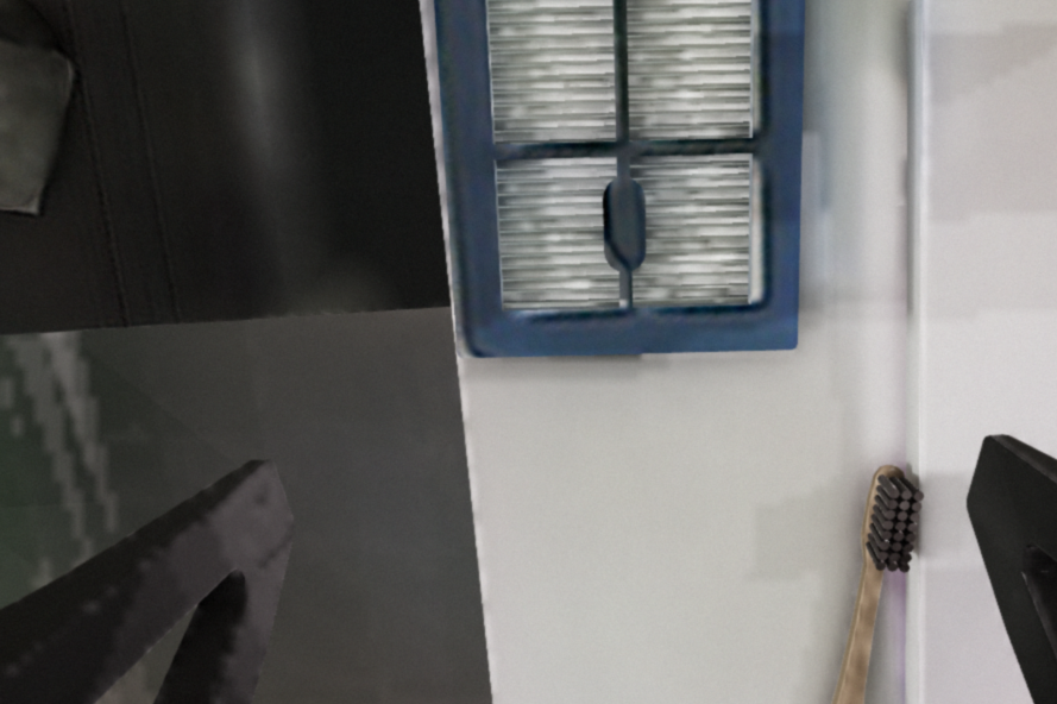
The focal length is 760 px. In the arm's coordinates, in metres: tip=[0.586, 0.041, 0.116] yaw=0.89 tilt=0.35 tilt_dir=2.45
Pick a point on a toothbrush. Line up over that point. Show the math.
Toothbrush: at (884, 500)
Spot straight below the gripper: (618, 335)
Offset right in the picture: about 0.070 m
Offset up in the picture: about -0.050 m
Picture right, in the arm's axes = (cos(yaw), sin(yaw)) = (cos(0.89), sin(0.89)) = (0.629, 0.777)
Picture up, in the arm's axes = (-sin(yaw), cos(yaw)) = (-0.777, 0.629)
Move = offset right * picture right + offset up * picture up = 0.070 * (0.629, 0.777) + (-0.050) * (-0.777, 0.629) = (0.083, 0.023) m
Target = tip + move = (0.586, 0.041) + (0.083, 0.023) = (0.669, 0.064) m
Distance to move = sqrt(0.083^2 + 0.023^2) = 0.086 m
Already lined up (within 0.02 m)? 0.086 >= 0.02, so no
